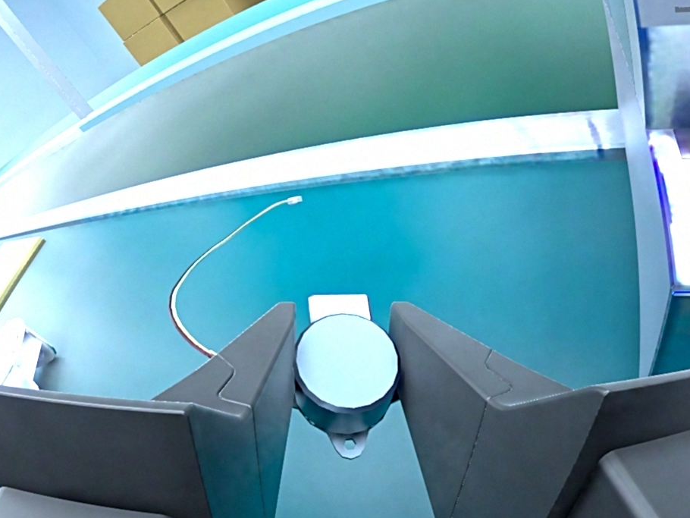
In this image, the depth of the point at (582, 192) is roughly 0.231 m.
In this image, the depth of the point at (493, 3) is roughly 0.443 m.
Comparing the point at (243, 77) and the point at (544, 186), the more distant object is the point at (243, 77).
The estimated distance from the point at (397, 271) to the point at (243, 77) is 0.523 m.
